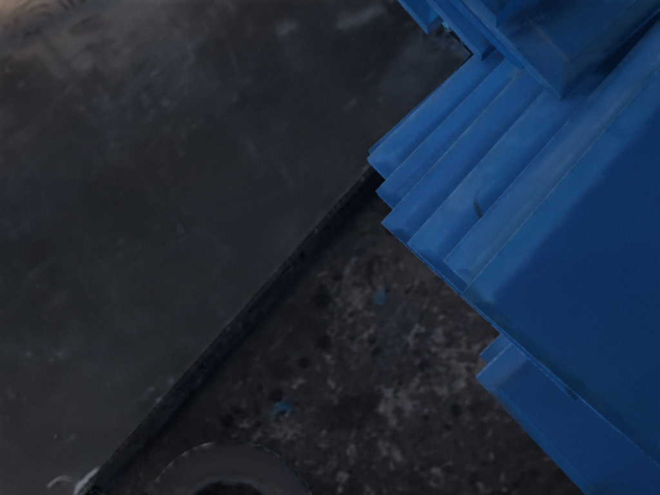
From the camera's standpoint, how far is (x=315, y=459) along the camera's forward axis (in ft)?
2.305

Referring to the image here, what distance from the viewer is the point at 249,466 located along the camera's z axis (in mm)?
610

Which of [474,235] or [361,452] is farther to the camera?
[361,452]

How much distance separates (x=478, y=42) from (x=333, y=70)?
0.576 feet

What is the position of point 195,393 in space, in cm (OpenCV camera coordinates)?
(-8.3, 9.1, 71.2)

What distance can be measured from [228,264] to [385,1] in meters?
0.184

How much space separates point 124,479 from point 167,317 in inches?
4.27

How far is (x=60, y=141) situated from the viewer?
70.5cm

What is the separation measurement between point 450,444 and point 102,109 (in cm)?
29.4

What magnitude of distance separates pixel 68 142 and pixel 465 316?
0.265 m

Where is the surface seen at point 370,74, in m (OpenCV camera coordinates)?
(0.024, -0.104, 0.687)

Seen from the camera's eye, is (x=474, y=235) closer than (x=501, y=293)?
No

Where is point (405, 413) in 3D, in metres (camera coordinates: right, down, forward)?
(0.046, 0.101, 0.698)

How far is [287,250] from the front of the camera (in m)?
0.688

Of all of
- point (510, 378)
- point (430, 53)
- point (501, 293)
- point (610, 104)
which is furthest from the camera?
point (430, 53)

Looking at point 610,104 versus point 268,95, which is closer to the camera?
point 610,104

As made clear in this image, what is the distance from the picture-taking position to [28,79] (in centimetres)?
70.9

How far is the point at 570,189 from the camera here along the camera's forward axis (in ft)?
1.285

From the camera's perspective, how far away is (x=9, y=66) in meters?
0.711

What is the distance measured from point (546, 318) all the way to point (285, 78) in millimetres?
347

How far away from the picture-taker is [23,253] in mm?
705

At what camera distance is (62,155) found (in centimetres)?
70.5

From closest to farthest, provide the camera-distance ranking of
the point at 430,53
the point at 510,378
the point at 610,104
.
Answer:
the point at 610,104
the point at 510,378
the point at 430,53
